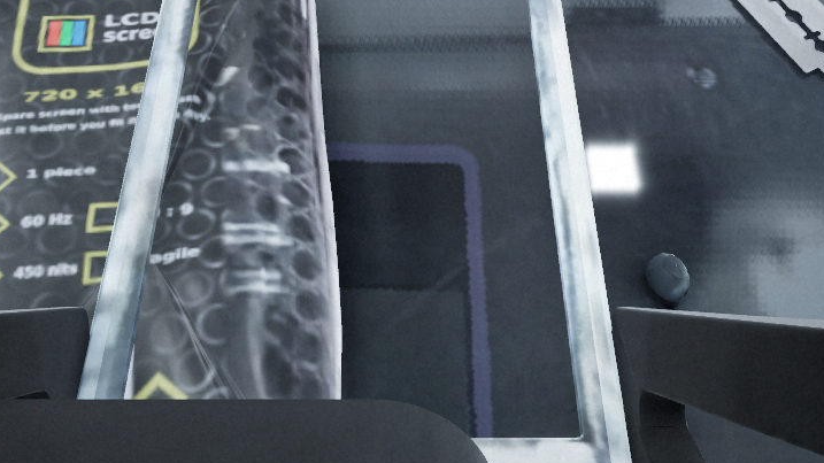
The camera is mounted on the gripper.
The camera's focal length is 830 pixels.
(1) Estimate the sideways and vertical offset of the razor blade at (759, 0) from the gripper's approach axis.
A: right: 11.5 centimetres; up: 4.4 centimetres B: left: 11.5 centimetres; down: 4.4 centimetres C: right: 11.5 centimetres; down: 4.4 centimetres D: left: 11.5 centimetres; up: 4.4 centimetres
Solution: A: right: 11.5 centimetres; up: 4.4 centimetres
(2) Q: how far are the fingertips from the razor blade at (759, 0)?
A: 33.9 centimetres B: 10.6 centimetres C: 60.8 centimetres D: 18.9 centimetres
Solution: D: 18.9 centimetres
